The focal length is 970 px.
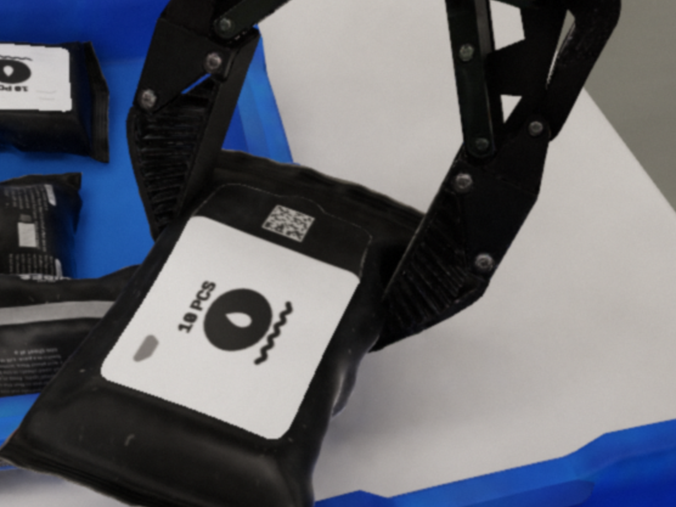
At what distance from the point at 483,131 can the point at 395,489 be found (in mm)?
194

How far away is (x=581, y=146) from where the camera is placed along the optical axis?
568 millimetres

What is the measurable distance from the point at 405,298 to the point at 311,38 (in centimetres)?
35.3

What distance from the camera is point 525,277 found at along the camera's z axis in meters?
0.496

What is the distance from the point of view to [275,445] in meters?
0.241

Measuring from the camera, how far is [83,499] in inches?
15.16

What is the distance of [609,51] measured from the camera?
1980mm

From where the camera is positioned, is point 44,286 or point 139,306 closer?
point 139,306

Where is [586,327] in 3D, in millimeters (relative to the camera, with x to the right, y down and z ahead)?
(118, 36, 479)

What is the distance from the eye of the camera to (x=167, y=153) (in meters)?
0.290

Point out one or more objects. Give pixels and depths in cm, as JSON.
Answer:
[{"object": "black package", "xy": [281, 285], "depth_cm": 27.9}]

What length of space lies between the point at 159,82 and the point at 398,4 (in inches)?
15.39

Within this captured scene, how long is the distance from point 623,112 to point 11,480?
164.6 cm

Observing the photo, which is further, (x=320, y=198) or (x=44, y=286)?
(x=44, y=286)

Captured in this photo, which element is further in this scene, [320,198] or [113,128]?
[113,128]

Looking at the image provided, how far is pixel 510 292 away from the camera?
1.602 feet

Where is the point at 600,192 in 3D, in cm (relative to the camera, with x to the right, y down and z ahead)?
(14.0, -3.2, 54.4)

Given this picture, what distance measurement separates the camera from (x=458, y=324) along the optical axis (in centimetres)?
47.1
